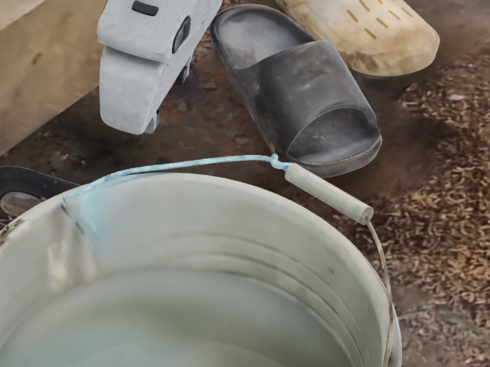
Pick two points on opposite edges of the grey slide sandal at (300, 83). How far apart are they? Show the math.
Actual span ≈ 10.7 cm
Opposite edges: (249, 113), (342, 59)
Span in the image = √((342 − 249)² + (113 − 59)²) = 108 px
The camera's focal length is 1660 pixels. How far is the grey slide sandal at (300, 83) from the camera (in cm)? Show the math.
Distance from the camera = focal length × actual span ÷ span in the image = 1660 × 10.7 ÷ 108 = 164.5 cm
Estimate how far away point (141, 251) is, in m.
1.327
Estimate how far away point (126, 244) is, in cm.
131.9
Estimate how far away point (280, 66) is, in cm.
162.0
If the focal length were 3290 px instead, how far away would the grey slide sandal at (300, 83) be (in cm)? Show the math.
Distance from the camera = focal length × actual span ÷ span in the image = 3290 × 10.7 ÷ 108 = 326.0 cm
